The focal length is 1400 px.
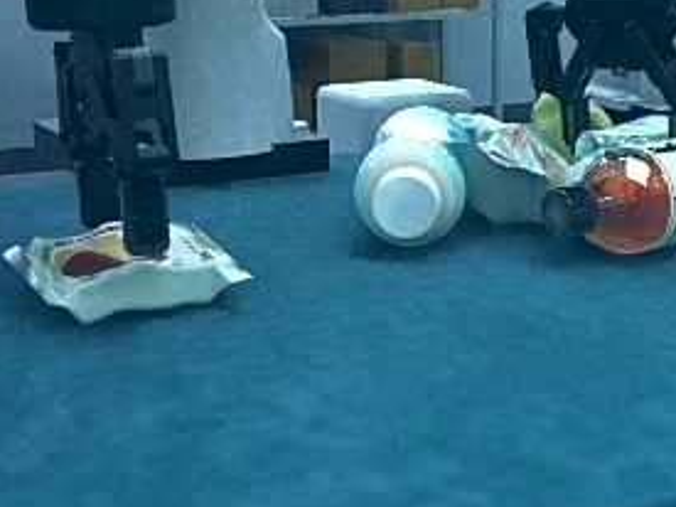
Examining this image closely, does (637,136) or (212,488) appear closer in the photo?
(212,488)

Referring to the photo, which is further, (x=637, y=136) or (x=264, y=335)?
(x=637, y=136)

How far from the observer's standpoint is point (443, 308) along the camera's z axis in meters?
0.75

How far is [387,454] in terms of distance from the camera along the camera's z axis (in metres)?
0.56

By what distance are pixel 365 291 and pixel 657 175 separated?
7.42 inches

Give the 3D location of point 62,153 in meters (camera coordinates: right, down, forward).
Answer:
(-0.211, -0.078, 1.139)

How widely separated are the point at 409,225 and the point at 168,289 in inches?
6.26

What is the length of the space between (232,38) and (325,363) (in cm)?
44.4

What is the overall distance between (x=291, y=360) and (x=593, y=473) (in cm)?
18.9

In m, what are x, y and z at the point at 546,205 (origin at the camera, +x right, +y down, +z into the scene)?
(0.123, -0.028, 0.820)

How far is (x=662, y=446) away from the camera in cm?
55.4

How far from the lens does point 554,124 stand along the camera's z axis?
1.01 meters

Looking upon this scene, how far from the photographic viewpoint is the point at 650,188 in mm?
811

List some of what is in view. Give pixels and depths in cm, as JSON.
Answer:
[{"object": "tea drink bottle", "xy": [628, 178], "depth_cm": 81.2}, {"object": "white square snack packet", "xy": [197, 274], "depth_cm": 75.6}]

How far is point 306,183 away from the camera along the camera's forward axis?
107.4 centimetres

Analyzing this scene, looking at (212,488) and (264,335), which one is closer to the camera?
(212,488)

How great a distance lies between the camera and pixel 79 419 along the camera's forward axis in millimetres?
613

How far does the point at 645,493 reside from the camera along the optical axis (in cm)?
51.2
